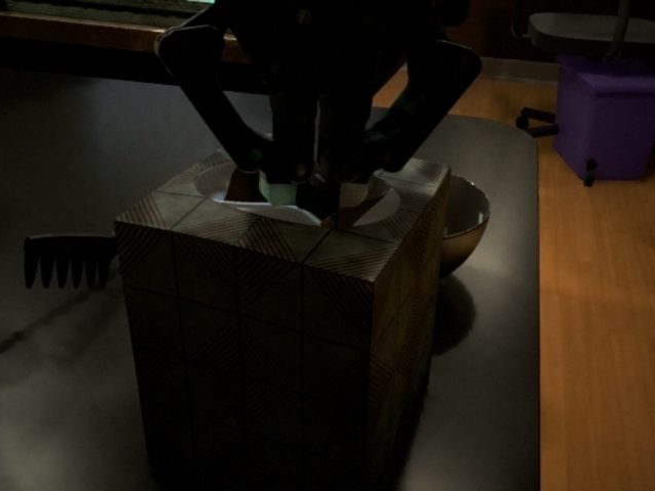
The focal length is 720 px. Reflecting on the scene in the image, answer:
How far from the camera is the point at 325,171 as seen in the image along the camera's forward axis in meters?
0.30

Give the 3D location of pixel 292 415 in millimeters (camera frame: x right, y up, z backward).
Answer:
(-14, -68, -289)

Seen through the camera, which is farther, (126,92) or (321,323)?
(126,92)

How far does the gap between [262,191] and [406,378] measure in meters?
0.11

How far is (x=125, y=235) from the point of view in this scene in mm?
281

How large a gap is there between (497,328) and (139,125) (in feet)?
1.55

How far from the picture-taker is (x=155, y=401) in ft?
1.04

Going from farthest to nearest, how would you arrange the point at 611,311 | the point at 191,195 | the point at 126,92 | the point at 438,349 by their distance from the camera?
the point at 611,311 → the point at 126,92 → the point at 438,349 → the point at 191,195

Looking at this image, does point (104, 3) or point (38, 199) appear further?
point (104, 3)

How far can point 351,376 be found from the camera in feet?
0.88

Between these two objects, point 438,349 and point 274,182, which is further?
point 438,349

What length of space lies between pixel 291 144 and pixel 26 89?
2.276ft

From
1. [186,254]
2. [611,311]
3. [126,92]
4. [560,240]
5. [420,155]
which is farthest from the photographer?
[560,240]

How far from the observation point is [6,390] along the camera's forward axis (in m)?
0.39

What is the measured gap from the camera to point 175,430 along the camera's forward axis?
321 millimetres

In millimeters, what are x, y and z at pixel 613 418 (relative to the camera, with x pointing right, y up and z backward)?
(579, -351, -1457)

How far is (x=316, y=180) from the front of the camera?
306 millimetres

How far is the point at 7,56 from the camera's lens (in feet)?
3.37

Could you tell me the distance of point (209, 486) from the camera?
13.06 inches

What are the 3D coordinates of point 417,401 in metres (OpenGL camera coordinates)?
(0.046, -0.080, -0.369)

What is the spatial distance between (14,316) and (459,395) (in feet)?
0.90

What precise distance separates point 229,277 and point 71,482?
141mm

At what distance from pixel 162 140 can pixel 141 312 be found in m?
0.46
